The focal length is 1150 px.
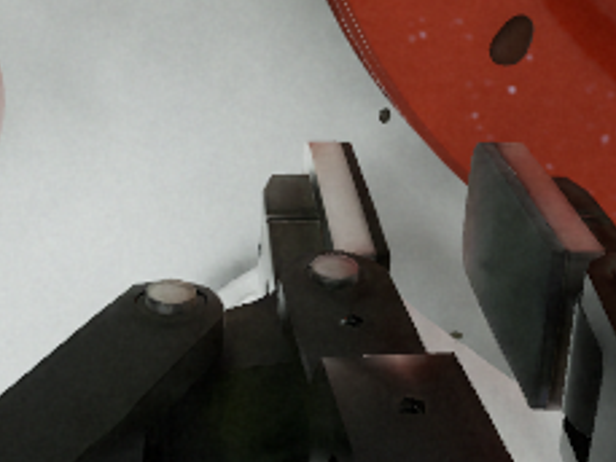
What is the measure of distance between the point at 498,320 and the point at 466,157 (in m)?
0.088

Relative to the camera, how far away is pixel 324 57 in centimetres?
26.5

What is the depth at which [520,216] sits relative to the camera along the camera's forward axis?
0.486ft

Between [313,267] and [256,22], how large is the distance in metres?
0.144

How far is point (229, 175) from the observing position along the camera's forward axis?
27.8 centimetres

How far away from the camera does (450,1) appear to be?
0.752ft

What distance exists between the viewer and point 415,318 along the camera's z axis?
236mm

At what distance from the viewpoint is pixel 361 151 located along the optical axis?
0.277m

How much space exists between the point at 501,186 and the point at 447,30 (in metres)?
0.083

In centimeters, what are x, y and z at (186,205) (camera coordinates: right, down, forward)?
(-3.0, -0.6, 28.1)

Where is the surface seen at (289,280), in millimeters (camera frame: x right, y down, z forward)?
(-2, 5, 125)

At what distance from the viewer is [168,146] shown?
0.896ft

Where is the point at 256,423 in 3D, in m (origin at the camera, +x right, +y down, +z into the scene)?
(-0.006, 0.020, 0.123)

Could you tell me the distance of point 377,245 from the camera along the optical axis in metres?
0.137

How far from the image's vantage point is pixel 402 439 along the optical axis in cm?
9.4
